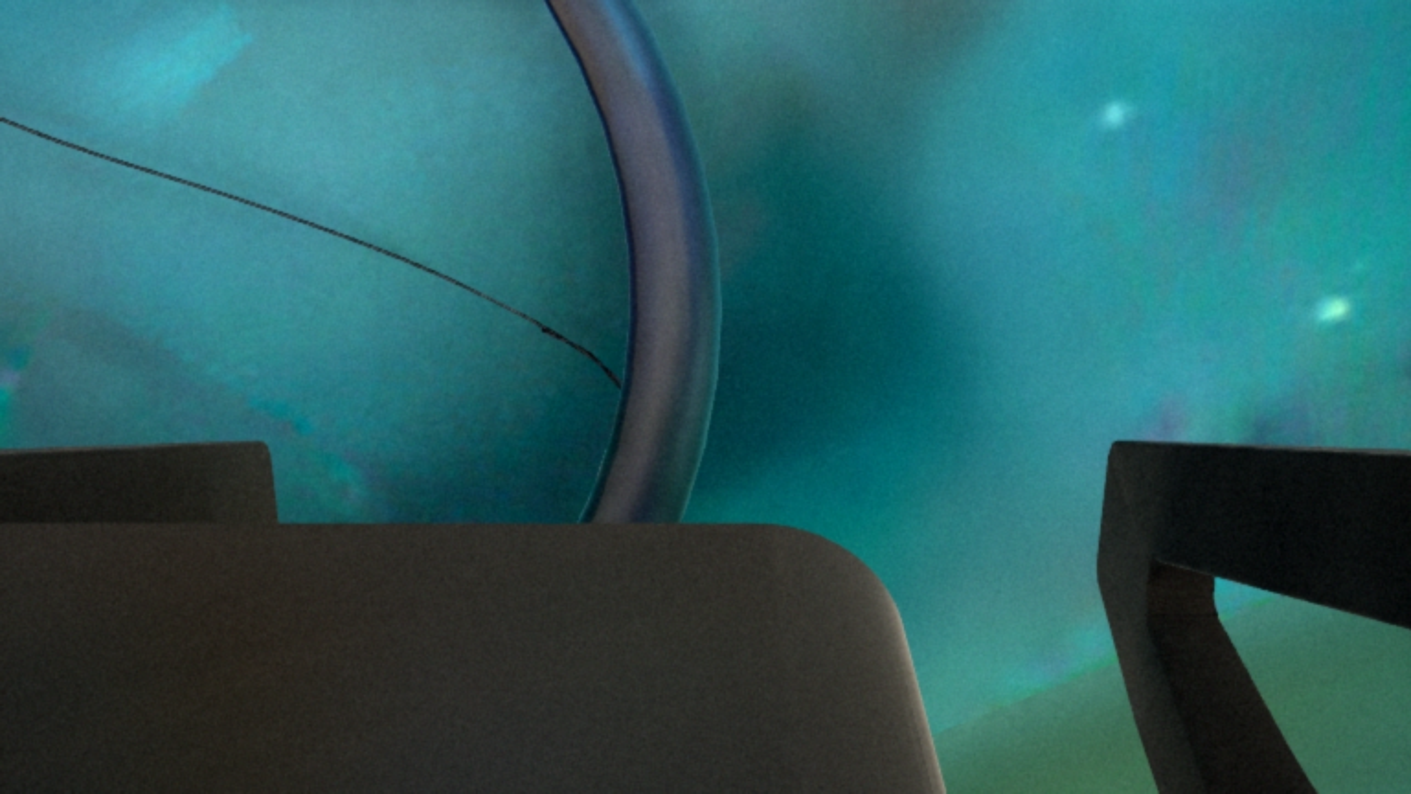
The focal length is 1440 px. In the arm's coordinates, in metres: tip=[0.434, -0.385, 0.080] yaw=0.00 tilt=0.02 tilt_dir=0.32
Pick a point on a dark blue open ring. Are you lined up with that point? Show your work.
Dark blue open ring: pixel (634, 70)
Where the gripper would land: (686, 306)
Offset right in the image ~ -0.006 m
Offset up in the image ~ 0.031 m
Image right, in the arm's axes = (cos(yaw), sin(yaw)) = (cos(0.00), sin(0.00)) = (1.000, 0.000)
Image up, in the arm's axes = (-sin(yaw), cos(yaw)) = (0.000, 1.000)
Move = offset right * image right + offset up * image up = -0.006 * (1.000, 0.000) + 0.031 * (0.000, 1.000) = (-0.006, 0.031) m
Target = tip + move = (0.434, -0.385) + (-0.006, 0.031) = (0.428, -0.354) m
Distance to move = sqrt((-0.006)**2 + 0.031**2) = 0.032 m
Lined up (within 0.02 m)? 0.032 >= 0.02, so no
